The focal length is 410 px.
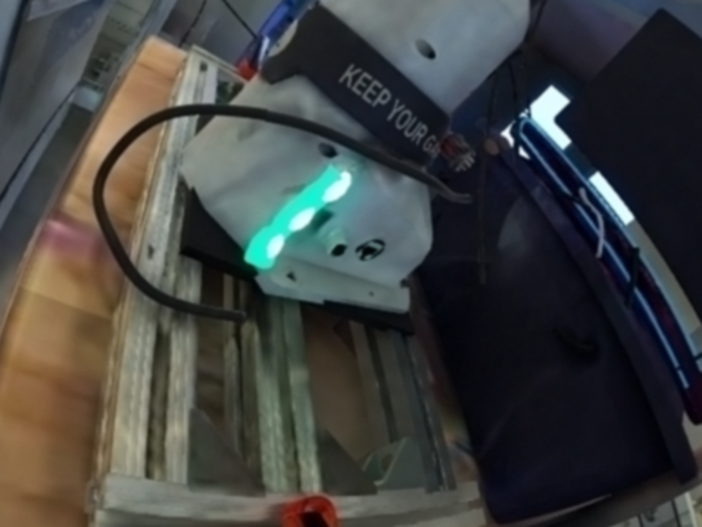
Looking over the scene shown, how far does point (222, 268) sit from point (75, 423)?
0.12m

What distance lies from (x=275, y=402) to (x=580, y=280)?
0.31m

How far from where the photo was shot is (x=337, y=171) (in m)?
0.21

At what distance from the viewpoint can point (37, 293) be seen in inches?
6.46

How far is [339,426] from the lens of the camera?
0.889 feet

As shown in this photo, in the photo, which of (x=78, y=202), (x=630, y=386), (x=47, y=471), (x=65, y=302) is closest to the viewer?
(x=47, y=471)

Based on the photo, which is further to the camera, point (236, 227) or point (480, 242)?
point (480, 242)

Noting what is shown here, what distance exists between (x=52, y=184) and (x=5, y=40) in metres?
0.89

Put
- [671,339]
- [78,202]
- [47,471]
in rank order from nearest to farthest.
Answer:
[47,471], [78,202], [671,339]

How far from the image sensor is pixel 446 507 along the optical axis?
0.854 ft

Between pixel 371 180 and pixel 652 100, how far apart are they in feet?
1.32

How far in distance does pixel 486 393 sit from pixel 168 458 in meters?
0.33

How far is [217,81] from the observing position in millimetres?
382

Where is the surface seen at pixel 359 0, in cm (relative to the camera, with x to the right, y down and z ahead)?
(1.0, -13.6, 18.2)

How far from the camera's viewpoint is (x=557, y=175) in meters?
0.41

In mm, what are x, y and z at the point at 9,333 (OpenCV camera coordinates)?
(-159, 36, 142)

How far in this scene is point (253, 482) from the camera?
0.16 metres

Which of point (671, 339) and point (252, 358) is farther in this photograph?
point (671, 339)

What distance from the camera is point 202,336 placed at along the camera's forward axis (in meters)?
0.23

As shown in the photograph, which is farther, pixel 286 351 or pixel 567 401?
pixel 567 401

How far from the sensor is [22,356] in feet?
0.47

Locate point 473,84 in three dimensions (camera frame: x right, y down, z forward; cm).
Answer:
(7.4, -10.1, 21.5)

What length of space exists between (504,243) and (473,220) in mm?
59
